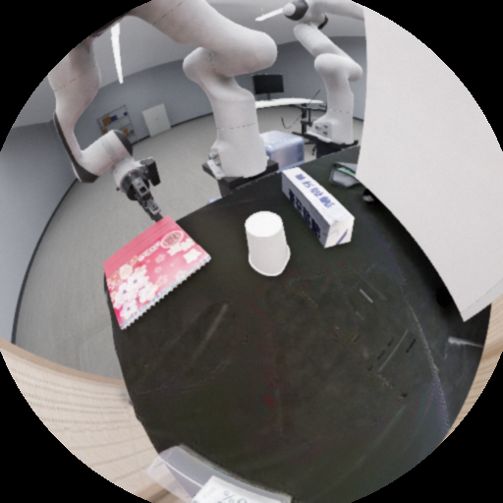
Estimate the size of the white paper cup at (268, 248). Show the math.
Real size ≈ 10.3 cm
Edges: (264, 211), (271, 275)
Size in pixels = √((271 − 264)² + (275 − 211)²) = 64 px
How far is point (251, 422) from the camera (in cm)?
15.9
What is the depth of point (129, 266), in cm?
33.5
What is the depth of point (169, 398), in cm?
18.3
